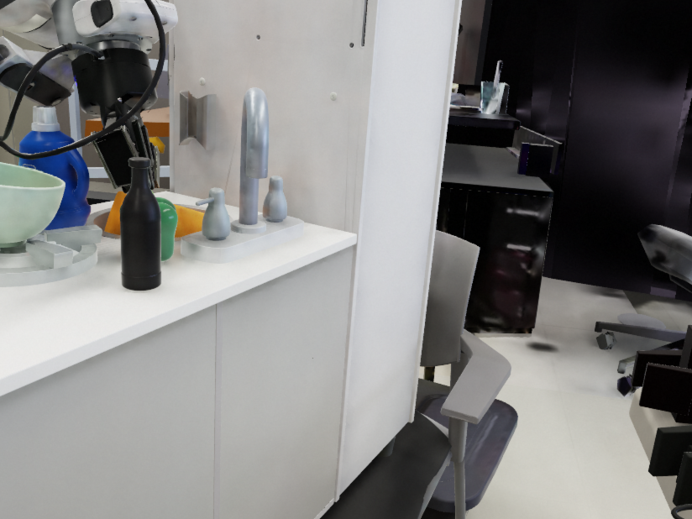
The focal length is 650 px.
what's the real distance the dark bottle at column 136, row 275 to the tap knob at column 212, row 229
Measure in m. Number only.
0.115

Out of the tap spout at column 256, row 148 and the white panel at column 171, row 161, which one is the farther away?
white panel

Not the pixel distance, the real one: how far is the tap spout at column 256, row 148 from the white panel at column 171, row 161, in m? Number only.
0.357

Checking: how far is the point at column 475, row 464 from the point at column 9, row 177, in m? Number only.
1.054

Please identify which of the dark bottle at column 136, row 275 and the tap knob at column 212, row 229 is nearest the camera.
dark bottle

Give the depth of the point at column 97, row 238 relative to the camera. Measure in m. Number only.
0.621

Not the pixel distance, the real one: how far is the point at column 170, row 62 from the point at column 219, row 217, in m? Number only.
0.328

